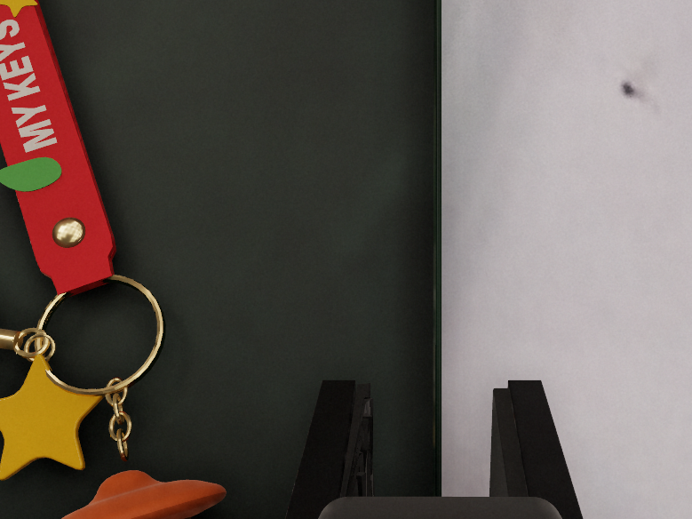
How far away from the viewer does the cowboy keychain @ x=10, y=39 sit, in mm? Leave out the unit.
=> 225
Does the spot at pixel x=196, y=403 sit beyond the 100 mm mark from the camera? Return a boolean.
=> True
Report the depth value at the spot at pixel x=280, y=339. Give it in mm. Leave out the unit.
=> 209
